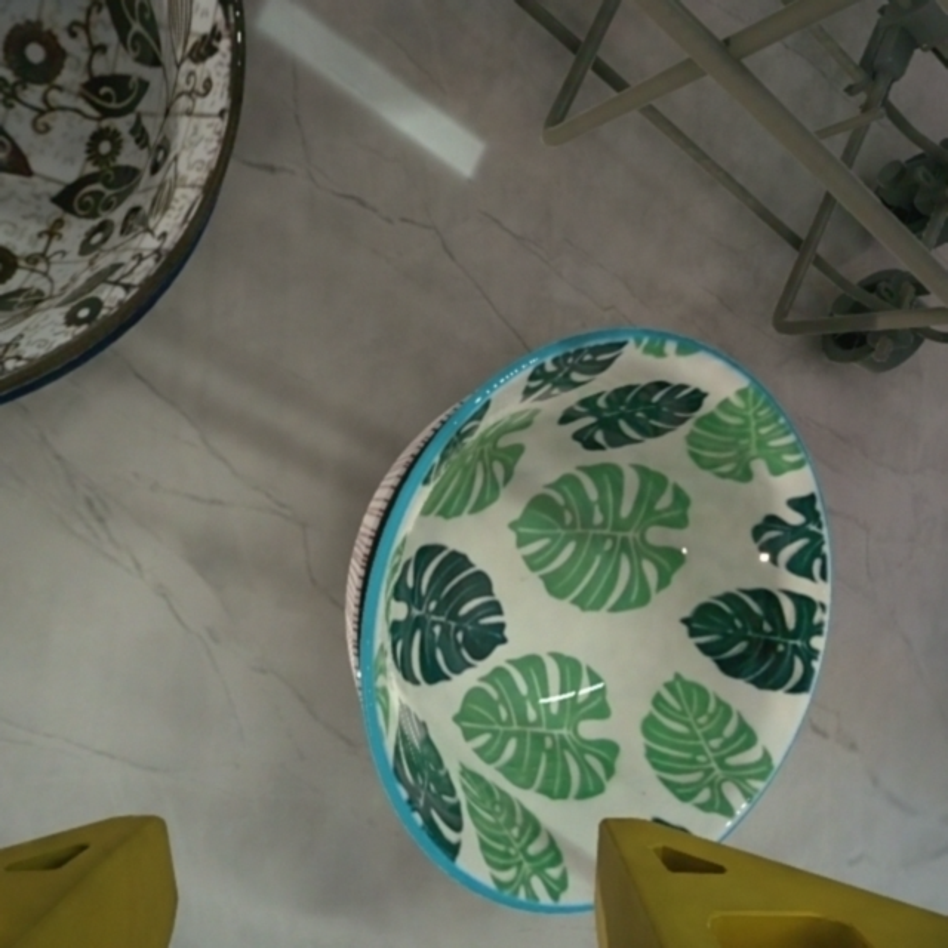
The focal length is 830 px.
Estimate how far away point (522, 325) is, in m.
0.239
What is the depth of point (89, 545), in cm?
19.2
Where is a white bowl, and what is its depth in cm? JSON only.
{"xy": [545, 553], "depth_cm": 21.5}
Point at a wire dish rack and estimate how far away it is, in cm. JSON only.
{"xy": [916, 187], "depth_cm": 27.1}
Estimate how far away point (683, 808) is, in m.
0.195
